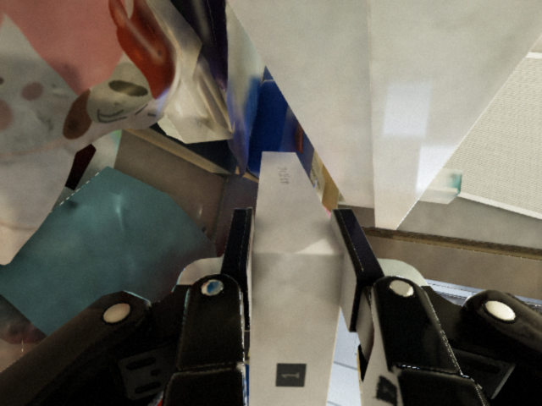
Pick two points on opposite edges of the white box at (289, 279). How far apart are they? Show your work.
Actual size ≈ 2.8 cm
Opposite edges: (251, 278), (341, 281)
Apparent size = √((341 − 251)² + (281 − 278)²) = 90 px
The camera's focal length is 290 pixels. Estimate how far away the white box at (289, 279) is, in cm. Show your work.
Distance = focal length × actual size ÷ apparent size = 290 × 2.8 ÷ 90 = 9.0 cm
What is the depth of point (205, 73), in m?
0.167
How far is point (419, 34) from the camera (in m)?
0.072
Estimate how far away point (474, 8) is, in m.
0.062
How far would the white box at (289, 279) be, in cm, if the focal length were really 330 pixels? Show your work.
Distance = focal length × actual size ÷ apparent size = 330 × 2.8 ÷ 90 = 10.3 cm
